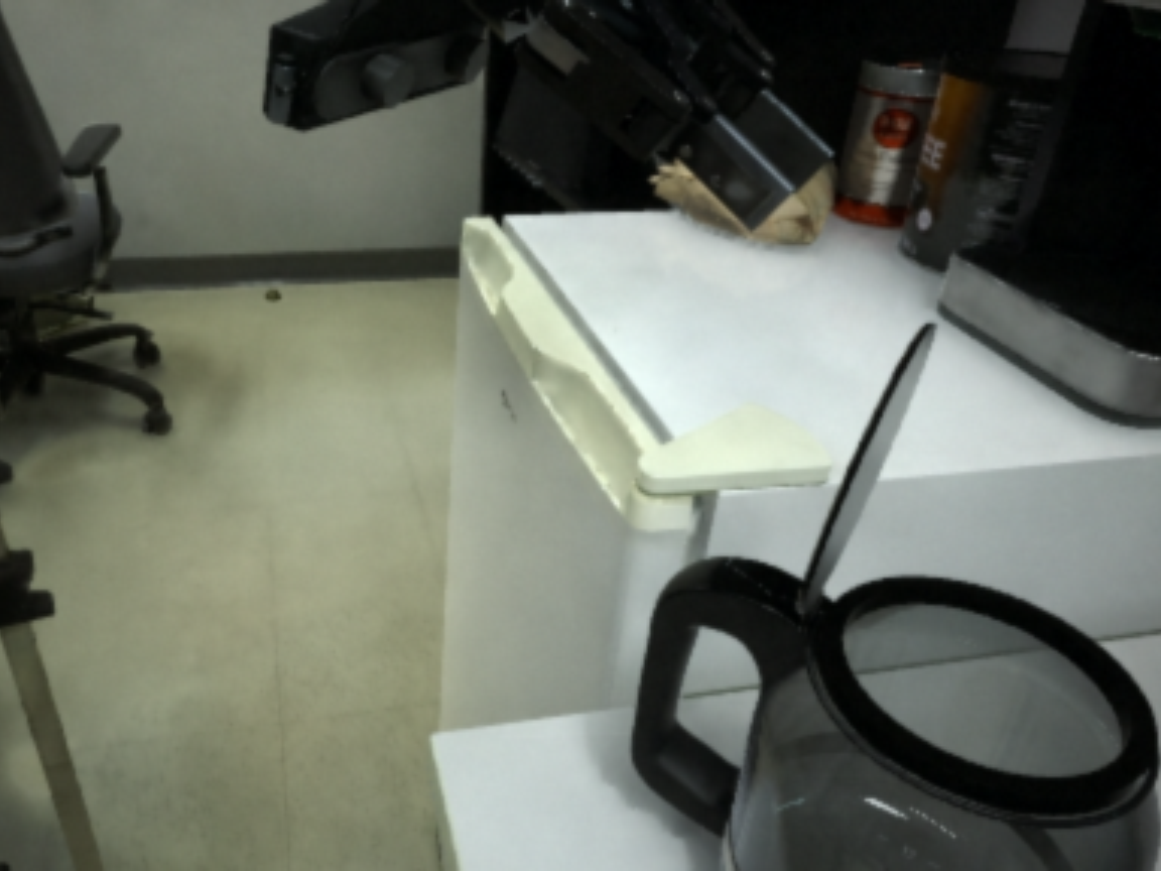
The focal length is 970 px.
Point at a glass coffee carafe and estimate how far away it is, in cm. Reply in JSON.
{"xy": [1056, 733], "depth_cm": 42.8}
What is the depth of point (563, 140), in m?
1.484
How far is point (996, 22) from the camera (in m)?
0.950
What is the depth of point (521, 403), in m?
0.699
